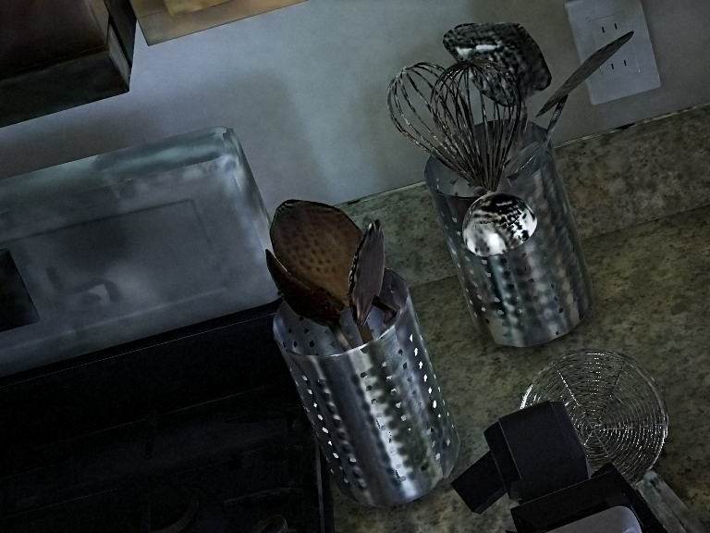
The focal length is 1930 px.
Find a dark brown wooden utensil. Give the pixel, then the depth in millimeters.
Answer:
[302, 294], 1643 millimeters

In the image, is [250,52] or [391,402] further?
[250,52]

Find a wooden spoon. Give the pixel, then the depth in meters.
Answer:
[373, 274], 1.576 meters

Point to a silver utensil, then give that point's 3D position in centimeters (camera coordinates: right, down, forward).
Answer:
(656, 498), at (24.7, 18.9, 157.2)

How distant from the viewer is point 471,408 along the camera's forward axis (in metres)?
1.753

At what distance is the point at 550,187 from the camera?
67.66 inches

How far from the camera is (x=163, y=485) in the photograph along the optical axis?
1.787 metres

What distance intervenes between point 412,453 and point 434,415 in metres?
0.038

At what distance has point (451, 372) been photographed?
1802 millimetres

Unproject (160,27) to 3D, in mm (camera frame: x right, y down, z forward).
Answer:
(-144, -177, 1427)

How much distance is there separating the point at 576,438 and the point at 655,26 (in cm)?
65.5

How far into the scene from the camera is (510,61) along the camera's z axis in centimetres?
171.8

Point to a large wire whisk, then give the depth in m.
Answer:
[491,188], 1.735 m

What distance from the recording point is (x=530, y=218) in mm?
1590

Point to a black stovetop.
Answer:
[307, 473]

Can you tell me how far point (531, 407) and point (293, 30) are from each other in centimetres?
65.0

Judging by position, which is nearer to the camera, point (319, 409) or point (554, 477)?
point (554, 477)

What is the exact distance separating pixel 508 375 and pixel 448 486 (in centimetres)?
14.4

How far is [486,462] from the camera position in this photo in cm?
132.4

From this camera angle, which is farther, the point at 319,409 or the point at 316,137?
the point at 316,137

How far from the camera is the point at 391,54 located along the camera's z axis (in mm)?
1803

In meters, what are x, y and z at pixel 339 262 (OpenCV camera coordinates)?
(-0.013, -0.004, 1.628)
